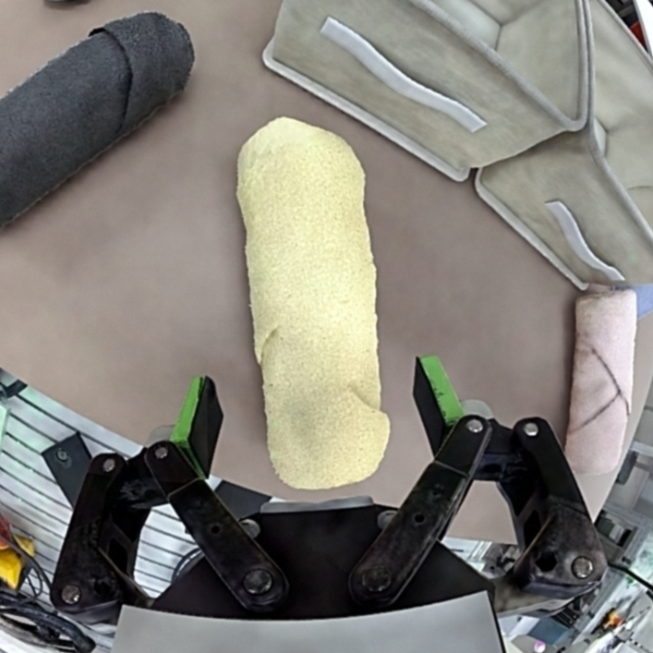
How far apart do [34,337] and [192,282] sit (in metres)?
0.138

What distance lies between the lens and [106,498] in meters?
0.087

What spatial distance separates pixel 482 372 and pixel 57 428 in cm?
48.2

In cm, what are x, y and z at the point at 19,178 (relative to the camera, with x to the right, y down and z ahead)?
(-19.0, -9.1, 15.5)

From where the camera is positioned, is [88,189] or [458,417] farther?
[88,189]

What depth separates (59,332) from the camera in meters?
0.222

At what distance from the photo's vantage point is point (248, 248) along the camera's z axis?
0.211 metres

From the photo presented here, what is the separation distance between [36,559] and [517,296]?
723 millimetres

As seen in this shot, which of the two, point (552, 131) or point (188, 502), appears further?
point (552, 131)

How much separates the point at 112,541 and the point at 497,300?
354mm

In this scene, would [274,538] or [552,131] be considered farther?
[552,131]

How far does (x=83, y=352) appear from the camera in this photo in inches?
9.04

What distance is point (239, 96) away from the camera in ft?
0.805

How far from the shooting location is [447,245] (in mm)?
311

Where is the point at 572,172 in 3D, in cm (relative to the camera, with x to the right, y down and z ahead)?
(18.8, -11.1, 21.3)

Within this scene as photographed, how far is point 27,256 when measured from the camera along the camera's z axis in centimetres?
20.8

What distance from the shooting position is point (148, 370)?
246mm
